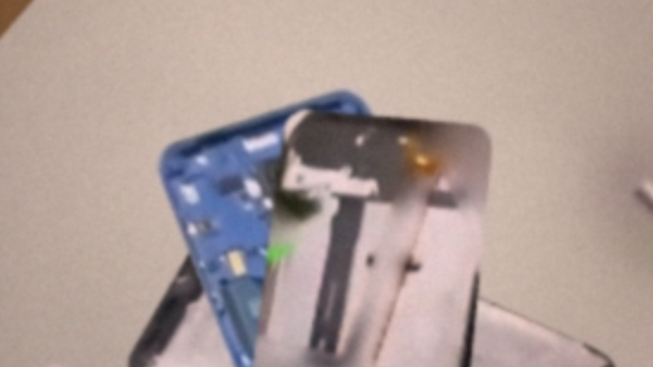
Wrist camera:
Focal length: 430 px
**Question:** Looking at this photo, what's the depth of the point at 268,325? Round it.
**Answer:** Roughly 0.14 m

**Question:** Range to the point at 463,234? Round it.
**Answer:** Roughly 0.14 m

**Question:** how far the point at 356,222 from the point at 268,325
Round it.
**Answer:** Roughly 0.05 m

